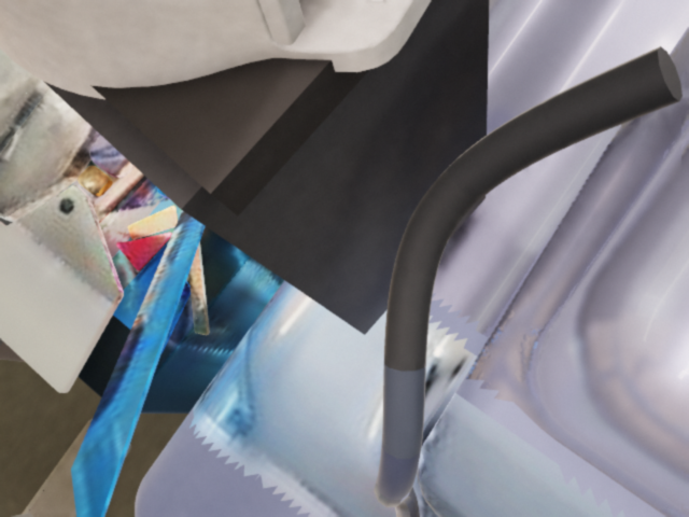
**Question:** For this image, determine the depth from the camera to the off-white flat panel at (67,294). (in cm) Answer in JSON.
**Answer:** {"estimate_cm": 63.9}

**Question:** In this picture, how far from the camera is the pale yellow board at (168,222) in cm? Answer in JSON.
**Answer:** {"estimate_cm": 66.9}

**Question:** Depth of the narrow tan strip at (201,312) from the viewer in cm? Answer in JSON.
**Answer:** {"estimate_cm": 63.8}

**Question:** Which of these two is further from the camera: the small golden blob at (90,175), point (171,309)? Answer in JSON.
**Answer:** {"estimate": "small golden blob at (90,175)"}

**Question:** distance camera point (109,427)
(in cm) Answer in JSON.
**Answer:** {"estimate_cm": 35.2}

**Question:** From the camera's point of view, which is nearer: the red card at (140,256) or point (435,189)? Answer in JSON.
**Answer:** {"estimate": "point (435,189)"}

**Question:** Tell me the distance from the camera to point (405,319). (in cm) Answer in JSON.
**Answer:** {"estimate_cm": 23.8}

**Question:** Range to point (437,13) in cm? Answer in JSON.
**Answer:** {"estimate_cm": 24.7}

